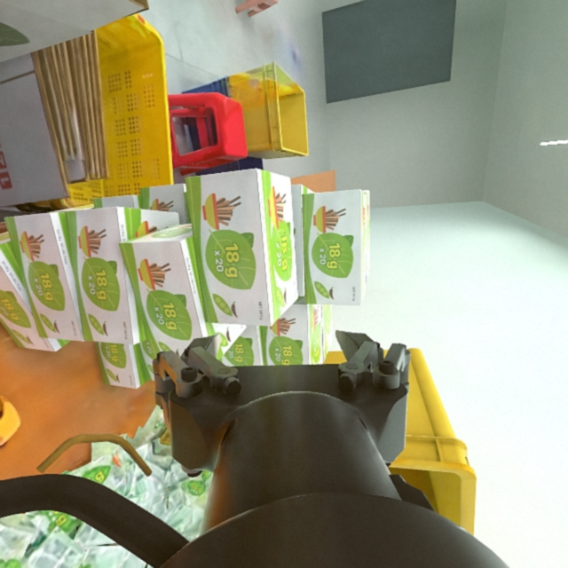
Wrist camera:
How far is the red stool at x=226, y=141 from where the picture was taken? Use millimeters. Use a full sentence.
Looking through the camera, the red stool at x=226, y=141 is about 1333 millimeters away.
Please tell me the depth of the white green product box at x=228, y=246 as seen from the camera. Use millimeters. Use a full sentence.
The z-distance from the camera to the white green product box at x=228, y=246 is 270 millimeters.
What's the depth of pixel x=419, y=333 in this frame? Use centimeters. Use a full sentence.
Relative to the camera, pixel x=419, y=333 sits at a depth of 164.0 centimeters.
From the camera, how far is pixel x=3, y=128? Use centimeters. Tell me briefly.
The z-distance from the camera to pixel x=3, y=128 is 56.1 centimeters.
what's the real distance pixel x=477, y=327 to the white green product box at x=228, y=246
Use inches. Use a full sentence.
The actual distance between pixel x=477, y=327 and the white green product box at x=228, y=246 is close to 70.3 inches.
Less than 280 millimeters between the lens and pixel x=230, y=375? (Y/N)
Y
